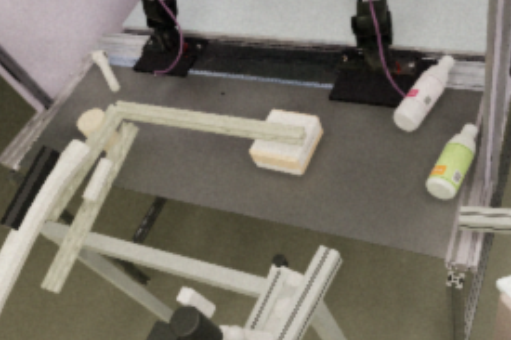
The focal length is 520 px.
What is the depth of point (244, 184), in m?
1.159
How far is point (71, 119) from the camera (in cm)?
142.0
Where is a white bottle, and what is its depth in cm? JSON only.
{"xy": [437, 75], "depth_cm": 112.3}
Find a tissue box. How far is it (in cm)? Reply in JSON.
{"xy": [270, 149], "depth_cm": 111.5}
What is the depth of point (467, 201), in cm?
100.9
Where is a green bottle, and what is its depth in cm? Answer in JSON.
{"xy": [439, 183], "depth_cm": 97.9}
